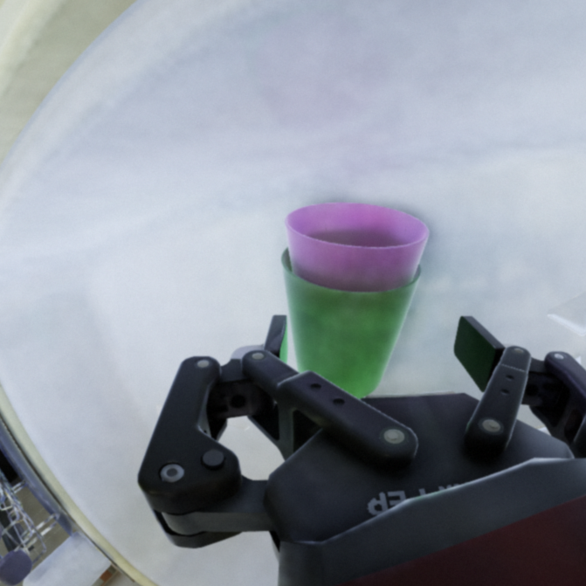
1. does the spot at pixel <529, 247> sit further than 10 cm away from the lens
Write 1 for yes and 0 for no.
1
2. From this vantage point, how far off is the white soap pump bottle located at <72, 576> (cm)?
I'd estimate 25 cm.
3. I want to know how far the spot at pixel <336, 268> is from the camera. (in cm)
Its depth is about 15 cm.
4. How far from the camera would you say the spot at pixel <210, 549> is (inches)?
It's about 14 in away.
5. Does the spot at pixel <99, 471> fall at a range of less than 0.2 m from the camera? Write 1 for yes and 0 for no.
0
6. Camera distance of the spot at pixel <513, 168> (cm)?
Looks like 16 cm.
